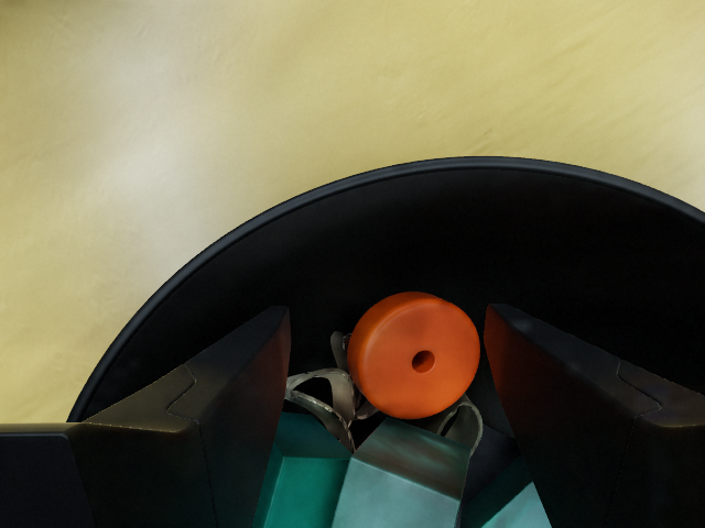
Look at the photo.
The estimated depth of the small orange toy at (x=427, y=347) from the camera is 132 millimeters.
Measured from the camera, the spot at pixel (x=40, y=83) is 150 millimeters away.
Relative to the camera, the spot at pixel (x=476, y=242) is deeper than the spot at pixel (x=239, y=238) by 41 millimeters.
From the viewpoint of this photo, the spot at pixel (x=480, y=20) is 149 millimeters away.
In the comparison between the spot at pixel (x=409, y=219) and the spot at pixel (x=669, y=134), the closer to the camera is the spot at pixel (x=409, y=219).
